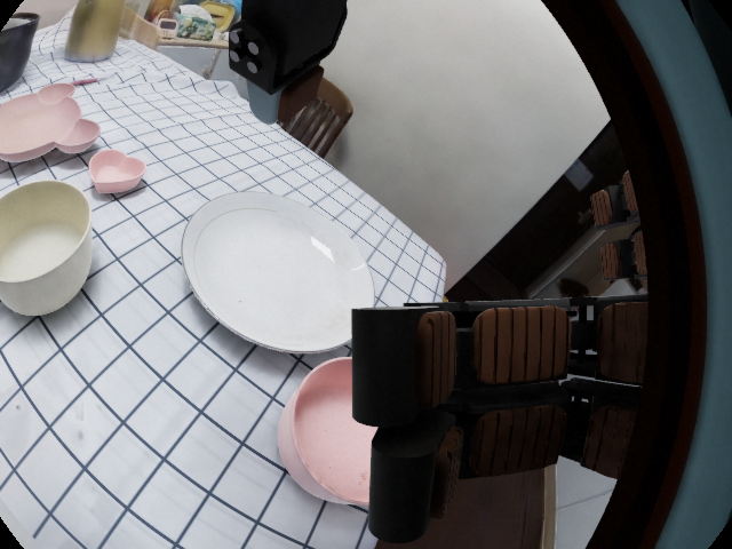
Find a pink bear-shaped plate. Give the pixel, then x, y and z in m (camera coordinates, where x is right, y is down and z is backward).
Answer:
[62,128], at (-0.410, -0.197, -0.224)

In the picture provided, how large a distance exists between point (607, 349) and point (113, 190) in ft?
1.275

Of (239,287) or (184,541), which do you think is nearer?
(184,541)

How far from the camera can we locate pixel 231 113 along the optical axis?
485mm

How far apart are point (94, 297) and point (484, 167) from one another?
1.160 metres

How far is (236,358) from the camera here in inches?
8.77

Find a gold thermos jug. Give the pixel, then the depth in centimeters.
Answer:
(105,50), 36.3 centimeters

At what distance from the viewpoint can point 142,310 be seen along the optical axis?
198mm

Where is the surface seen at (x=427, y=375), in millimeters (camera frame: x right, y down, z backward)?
(10, 17, -47)

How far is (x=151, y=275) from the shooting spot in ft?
0.728

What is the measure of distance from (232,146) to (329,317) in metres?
0.328

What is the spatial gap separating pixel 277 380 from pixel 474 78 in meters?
1.110

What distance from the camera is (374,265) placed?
1.355 feet

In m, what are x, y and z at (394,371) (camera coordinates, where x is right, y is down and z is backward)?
(0.004, 0.015, -0.045)

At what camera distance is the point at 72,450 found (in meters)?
0.103

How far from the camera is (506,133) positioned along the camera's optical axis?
36.82 inches

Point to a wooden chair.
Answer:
[339,109]

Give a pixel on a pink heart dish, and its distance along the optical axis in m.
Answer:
[122,173], 0.257 m

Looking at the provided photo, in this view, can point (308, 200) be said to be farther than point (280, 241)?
Yes

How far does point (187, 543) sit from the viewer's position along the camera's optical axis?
0.110 metres

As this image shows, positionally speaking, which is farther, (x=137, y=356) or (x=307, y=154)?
(x=307, y=154)

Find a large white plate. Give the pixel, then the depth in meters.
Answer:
(236, 260), 0.279 meters
